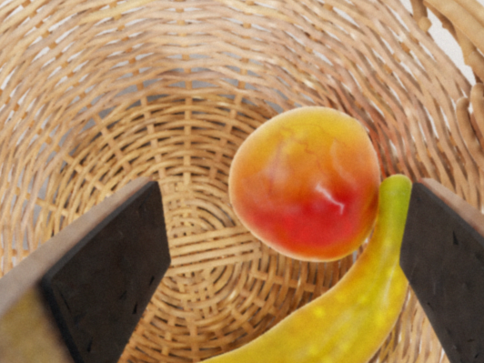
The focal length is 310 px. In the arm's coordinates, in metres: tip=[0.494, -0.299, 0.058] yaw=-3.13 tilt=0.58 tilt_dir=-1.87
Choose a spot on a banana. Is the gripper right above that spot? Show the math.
Banana: pixel (347, 328)
Going straight down, the gripper lands at: (273, 231)
Gap right in the picture ≈ 0.028 m
Gap up in the picture ≈ -0.033 m
Picture right, in the arm's axes = (cos(yaw), sin(yaw)) = (cos(-3.13), sin(-3.13)) = (-1.000, -0.012)
Picture up, in the arm's axes = (-sin(yaw), cos(yaw)) = (0.012, -1.000)
Move = gap right × picture right + gap up × picture up = 0.028 × (-1.000, -0.012) + (-0.033) × (0.012, -1.000) = (-0.028, 0.033) m
Goal = tip + move = (0.494, -0.299) + (-0.028, 0.033) = (0.466, -0.266) m
Length of the move = √((-0.028)² + 0.033²) = 0.043 m
Lined up (within 0.02 m)? 0.043 ≥ 0.02, so no
